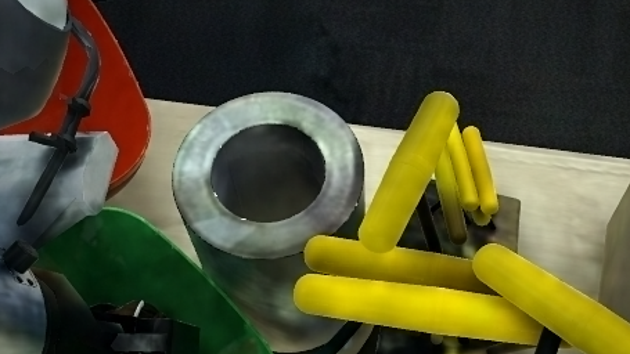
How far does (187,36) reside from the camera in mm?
1851

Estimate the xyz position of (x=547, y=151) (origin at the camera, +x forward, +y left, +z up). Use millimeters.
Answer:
(664, -175, 19)

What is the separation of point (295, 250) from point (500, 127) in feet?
4.27

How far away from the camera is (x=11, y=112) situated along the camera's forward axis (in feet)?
1.10

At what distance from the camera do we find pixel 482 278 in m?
0.39

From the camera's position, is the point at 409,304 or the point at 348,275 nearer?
the point at 409,304

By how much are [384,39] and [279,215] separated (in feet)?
4.16

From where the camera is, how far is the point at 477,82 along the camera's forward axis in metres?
1.76

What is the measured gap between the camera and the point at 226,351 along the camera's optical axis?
0.56 meters

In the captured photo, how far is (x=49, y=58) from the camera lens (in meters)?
0.34

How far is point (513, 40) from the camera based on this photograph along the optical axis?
180.4cm

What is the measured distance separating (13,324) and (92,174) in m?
0.08

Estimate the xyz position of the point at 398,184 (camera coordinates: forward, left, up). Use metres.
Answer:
(0.393, -0.037, -0.003)

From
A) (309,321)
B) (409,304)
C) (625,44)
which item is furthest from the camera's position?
(625,44)

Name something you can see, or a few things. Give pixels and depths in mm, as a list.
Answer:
- yellow cylinder (366, 303): 389 mm

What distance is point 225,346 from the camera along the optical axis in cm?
55.5

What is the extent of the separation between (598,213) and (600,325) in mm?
307

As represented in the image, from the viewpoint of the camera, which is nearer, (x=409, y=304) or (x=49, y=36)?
(x=49, y=36)
